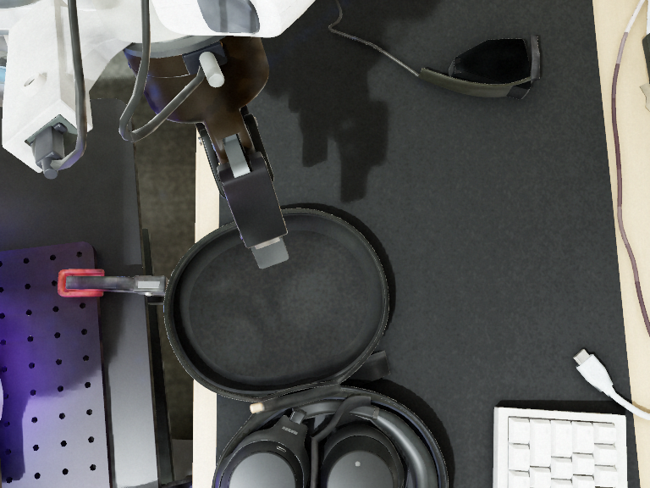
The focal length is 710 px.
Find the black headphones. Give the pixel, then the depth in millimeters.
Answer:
(341, 457), 613 millimeters

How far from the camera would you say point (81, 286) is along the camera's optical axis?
672mm

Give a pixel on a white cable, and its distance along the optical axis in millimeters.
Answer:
[595,369], 685 millimeters

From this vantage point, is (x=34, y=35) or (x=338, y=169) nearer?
(x=34, y=35)

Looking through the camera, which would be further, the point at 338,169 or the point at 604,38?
the point at 604,38

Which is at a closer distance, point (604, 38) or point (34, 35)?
point (34, 35)

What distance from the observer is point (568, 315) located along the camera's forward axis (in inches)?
27.78

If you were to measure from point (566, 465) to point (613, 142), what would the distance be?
1.099 feet

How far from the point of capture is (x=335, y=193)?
0.711 m

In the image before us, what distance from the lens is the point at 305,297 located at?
68.0 cm

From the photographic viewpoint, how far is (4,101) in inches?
14.39

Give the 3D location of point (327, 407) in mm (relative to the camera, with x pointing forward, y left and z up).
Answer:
(639, -2, -147)

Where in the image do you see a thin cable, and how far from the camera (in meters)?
(614, 99), 0.752 meters

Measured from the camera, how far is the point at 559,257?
71.6cm

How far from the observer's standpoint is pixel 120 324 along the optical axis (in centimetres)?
70.3

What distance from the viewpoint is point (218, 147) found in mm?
411

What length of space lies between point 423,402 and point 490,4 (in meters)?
0.425

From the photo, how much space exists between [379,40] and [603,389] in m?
0.416

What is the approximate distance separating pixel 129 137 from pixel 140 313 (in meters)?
0.444

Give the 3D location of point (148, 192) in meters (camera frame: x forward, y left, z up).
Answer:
(1.463, 0.363, 0.105)
